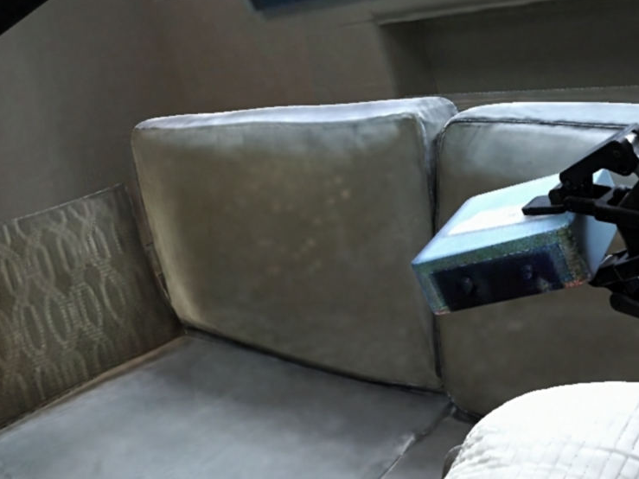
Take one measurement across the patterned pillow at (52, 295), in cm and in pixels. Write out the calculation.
Real size ~ 37.4 cm
Edges: (29, 215), (78, 385)
Size in pixels = sqrt((78 - 29)**2 + (385 - 215)**2) = 177 px
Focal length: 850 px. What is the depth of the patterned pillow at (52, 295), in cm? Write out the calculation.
Distance from the camera = focal length * real size / size in pixels = 850 * 37.4 / 177 = 179.6 cm
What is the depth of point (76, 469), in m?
1.513
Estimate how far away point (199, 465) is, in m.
1.424
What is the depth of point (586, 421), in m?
0.744
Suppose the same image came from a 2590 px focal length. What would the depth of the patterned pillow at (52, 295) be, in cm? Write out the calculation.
Distance from the camera = focal length * real size / size in pixels = 2590 * 37.4 / 177 = 547.3 cm
